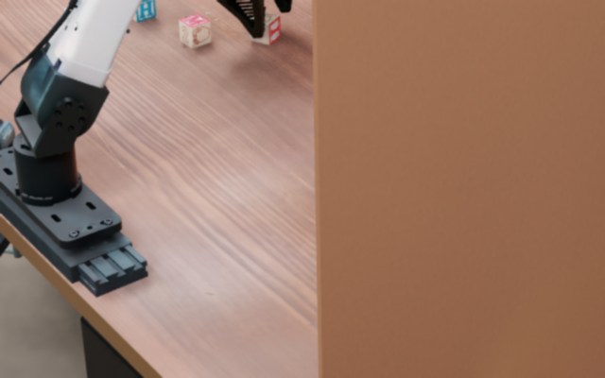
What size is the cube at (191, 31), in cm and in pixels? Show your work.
Actual size ≈ 4.3 cm
Endpoints: (179, 36), (210, 25)
Apparent size = √((210 - 179)² + (36 - 25)²) = 33 px
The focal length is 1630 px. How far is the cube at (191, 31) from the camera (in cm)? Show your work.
Depth = focal length × actual size / apparent size = 1630 × 4.3 / 33 = 212.4 cm
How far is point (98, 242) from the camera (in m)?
1.66
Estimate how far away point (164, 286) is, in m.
1.63
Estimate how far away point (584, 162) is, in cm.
131.6
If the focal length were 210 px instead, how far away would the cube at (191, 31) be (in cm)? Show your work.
Depth = focal length × actual size / apparent size = 210 × 4.3 / 33 = 27.4 cm
